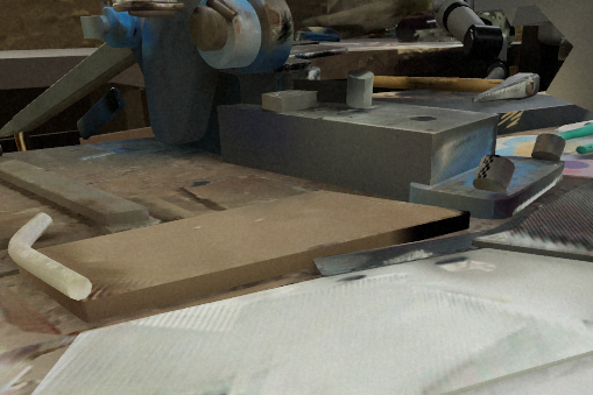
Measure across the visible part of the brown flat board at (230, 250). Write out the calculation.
True size ≈ 19.3 cm
Edge pixels: (42, 290), (439, 207)
Size in the image = √((439 - 42)² + (290 - 207)²) = 406 px
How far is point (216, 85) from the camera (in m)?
0.426
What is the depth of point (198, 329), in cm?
19.8
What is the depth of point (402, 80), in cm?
69.1
